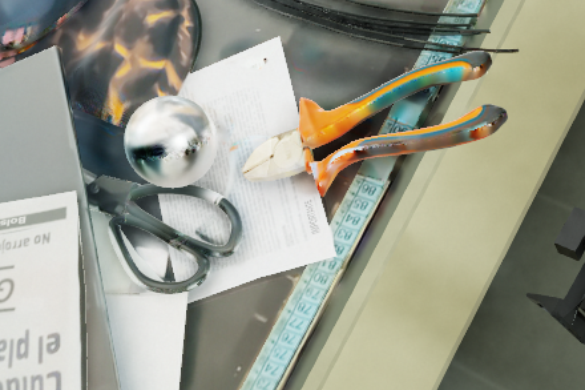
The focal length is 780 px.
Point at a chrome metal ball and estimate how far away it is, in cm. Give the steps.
Position in the image: (173, 140)
Opposite edges: (138, 108), (203, 174)
Apparent size = √((203 - 138)² + (174 - 108)²) = 93 px
Actual size ≈ 5.5 cm
Distance = focal length · actual size / apparent size = 780 · 5.5 / 93 = 46.1 cm
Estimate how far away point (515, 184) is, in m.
1.454
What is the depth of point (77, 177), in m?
0.494
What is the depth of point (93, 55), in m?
0.525
